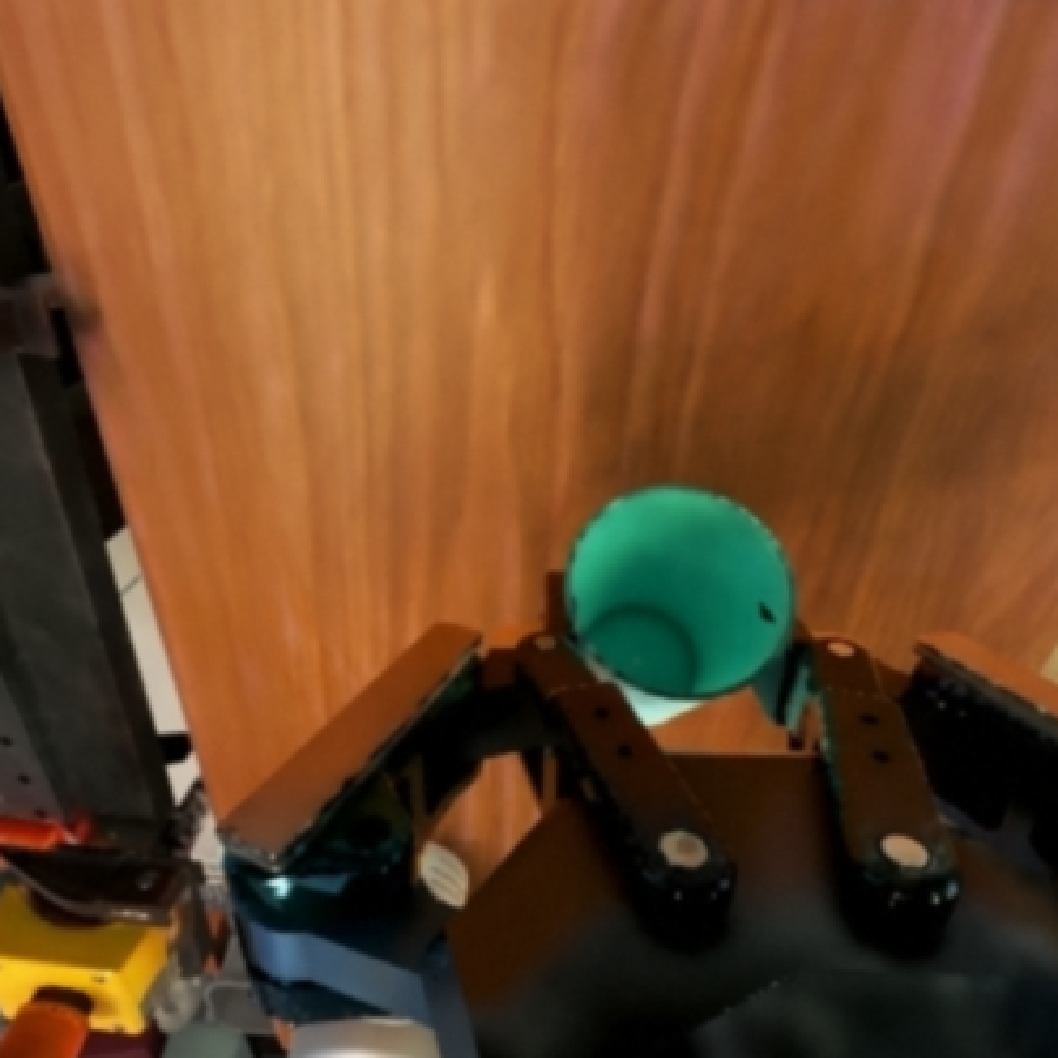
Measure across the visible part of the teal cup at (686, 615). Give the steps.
True span ≈ 4.9 cm
Edges: (637, 489), (718, 697)
Span in pixels = √((718 − 637)² + (697 − 489)²) = 223 px
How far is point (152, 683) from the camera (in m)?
1.315
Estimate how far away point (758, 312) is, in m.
0.179
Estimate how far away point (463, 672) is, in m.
0.115
